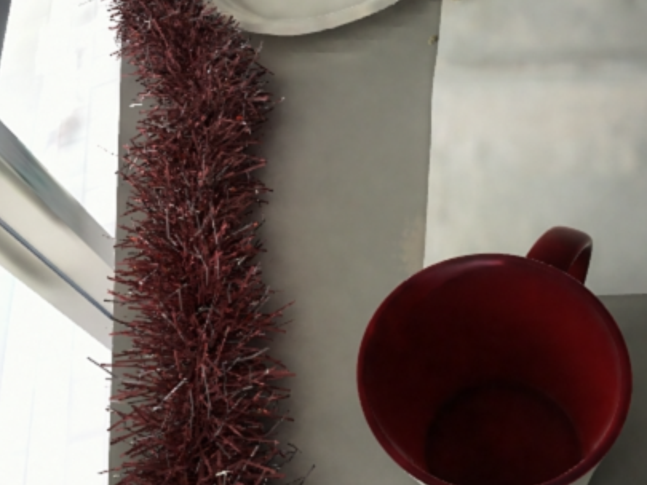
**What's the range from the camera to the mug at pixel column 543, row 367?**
29 cm

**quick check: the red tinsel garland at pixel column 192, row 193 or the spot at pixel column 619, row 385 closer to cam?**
the spot at pixel column 619, row 385

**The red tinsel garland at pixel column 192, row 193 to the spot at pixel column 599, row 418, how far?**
26 cm

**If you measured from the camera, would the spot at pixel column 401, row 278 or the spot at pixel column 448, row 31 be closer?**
the spot at pixel column 401, row 278

